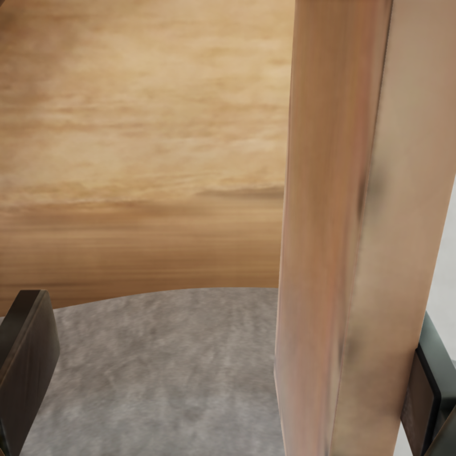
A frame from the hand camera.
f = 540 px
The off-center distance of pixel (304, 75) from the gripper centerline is 2.5 centimeters to the right.
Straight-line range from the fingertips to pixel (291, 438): 7.9 centimeters.
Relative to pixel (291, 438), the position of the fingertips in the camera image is higher.
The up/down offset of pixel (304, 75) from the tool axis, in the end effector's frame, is 5.2 centimeters up.
